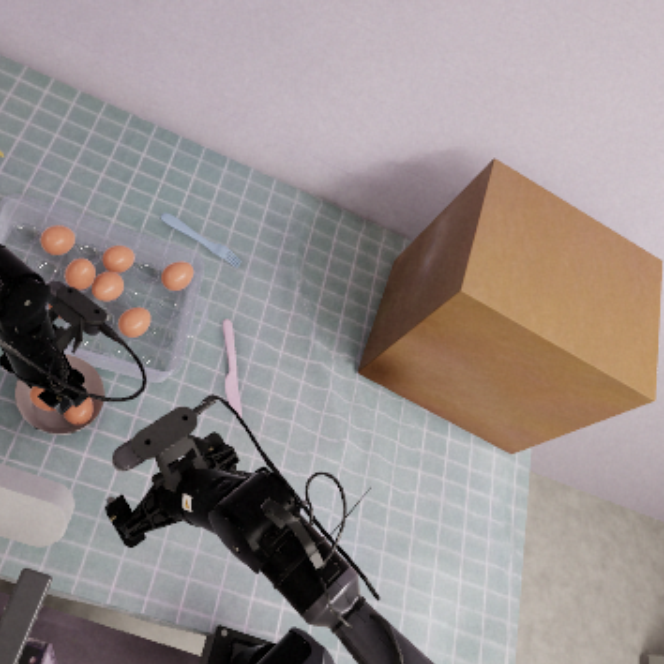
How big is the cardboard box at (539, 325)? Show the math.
True size ≈ 46.0 cm
Edge pixels: (401, 252), (656, 387)
Size in the image = sqrt((656 - 401)^2 + (387 - 252)^2) = 289 px
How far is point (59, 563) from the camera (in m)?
0.812
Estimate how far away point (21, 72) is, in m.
1.076
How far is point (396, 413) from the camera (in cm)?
107.8
